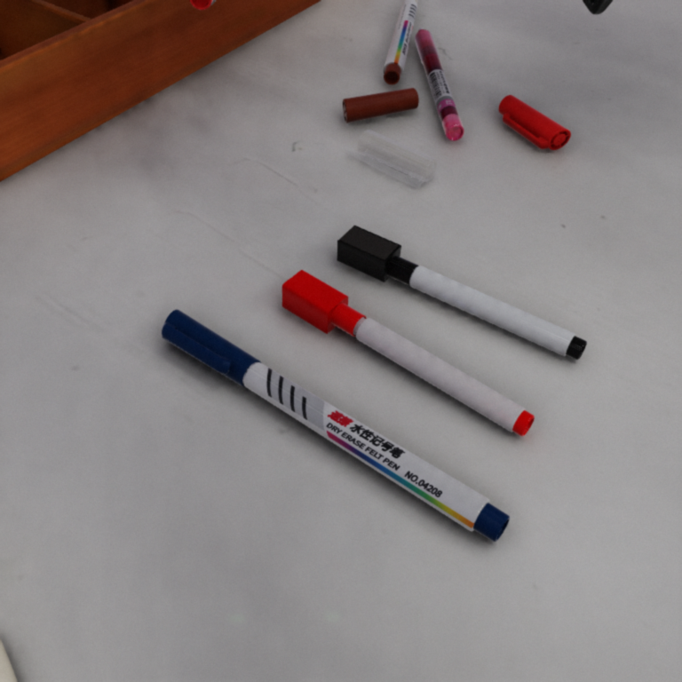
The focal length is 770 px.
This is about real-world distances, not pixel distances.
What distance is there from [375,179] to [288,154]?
4.7cm

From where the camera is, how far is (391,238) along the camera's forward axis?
337 mm

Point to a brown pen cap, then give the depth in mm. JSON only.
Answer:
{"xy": [410, 97], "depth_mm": 405}

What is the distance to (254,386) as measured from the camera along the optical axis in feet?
0.871

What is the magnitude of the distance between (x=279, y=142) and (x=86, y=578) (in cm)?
24.1

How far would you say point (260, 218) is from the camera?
34.5cm

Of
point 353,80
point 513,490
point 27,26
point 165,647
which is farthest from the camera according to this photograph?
point 353,80

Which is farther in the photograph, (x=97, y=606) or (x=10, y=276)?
(x=10, y=276)

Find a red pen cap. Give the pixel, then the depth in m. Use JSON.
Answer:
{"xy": [305, 289], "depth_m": 0.294}

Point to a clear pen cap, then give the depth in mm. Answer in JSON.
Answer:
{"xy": [382, 146], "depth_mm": 369}

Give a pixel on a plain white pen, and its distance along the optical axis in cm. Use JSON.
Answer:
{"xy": [435, 368], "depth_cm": 27.0}

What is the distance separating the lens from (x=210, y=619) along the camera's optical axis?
0.216 meters

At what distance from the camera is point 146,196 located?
35.5 cm

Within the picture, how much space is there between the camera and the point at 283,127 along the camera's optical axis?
0.400 metres

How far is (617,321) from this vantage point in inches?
11.95

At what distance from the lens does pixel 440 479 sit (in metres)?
0.236

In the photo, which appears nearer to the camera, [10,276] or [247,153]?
[10,276]

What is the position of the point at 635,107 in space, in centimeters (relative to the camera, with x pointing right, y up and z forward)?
(16.1, 12.8, 42.2)

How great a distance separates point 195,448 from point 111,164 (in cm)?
18.0

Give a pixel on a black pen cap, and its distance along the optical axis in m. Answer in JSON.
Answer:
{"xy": [372, 257], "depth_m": 0.309}

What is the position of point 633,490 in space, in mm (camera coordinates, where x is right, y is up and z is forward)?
(94, -48, 248)

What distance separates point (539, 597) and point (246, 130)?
27.4 cm
